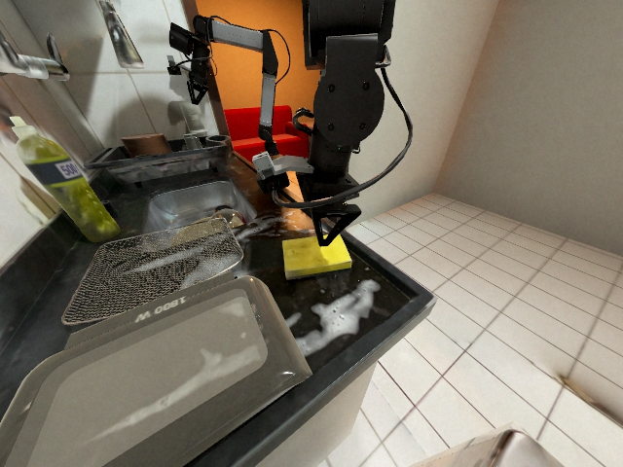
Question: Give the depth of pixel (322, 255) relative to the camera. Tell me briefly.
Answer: 34.1 cm or so.

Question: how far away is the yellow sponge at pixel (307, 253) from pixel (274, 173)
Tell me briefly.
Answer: roughly 15.5 cm

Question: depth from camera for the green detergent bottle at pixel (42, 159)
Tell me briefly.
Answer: Approximately 34.1 cm.

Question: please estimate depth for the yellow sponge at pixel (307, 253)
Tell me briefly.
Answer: Looks like 34.6 cm.

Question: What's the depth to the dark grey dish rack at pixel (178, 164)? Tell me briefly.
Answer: I'd estimate 72.1 cm.

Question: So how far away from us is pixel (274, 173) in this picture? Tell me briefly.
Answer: Pixel (274, 173) sits about 24.7 cm away.

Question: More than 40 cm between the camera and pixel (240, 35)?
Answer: Yes.

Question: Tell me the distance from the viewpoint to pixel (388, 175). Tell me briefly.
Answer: The camera is 191.2 cm from pixel (388, 175).

